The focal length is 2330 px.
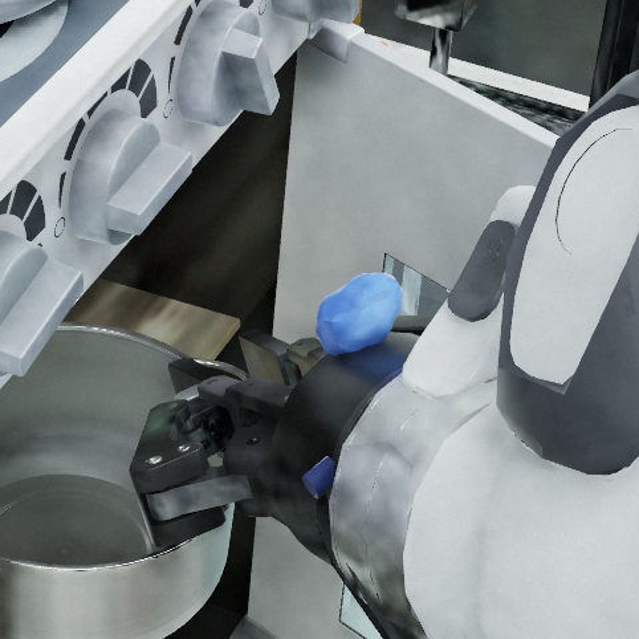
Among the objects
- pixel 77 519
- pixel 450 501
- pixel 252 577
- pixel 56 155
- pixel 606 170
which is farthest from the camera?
pixel 252 577

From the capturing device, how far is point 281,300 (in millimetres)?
947

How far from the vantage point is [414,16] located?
102.3cm

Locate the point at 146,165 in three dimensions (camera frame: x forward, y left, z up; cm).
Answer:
(70.4, 5.2, 4.7)

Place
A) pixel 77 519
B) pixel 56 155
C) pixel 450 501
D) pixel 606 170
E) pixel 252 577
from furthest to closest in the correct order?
pixel 252 577 → pixel 77 519 → pixel 56 155 → pixel 450 501 → pixel 606 170

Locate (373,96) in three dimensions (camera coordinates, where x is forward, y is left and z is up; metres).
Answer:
(0.856, -0.020, 0.082)

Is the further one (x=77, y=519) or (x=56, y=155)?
(x=77, y=519)

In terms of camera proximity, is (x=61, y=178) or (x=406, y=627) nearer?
(x=406, y=627)

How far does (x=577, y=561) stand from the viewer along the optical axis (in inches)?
21.09

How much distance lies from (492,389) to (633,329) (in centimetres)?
9.2

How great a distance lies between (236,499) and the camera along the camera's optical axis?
71.9 centimetres

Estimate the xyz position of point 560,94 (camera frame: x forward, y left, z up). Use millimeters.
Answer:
(1593, -165, 154)

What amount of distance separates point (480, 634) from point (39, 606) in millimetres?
218

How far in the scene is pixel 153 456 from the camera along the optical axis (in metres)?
0.726

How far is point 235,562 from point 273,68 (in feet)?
1.038

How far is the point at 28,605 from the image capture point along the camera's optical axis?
0.756 m

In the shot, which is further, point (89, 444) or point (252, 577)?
point (252, 577)

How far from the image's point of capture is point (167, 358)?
0.827m

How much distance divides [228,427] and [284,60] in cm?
14.3

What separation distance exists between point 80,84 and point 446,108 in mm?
223

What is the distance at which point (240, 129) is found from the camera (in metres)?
0.920

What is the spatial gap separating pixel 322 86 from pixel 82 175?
0.668ft

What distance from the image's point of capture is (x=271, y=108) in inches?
30.11
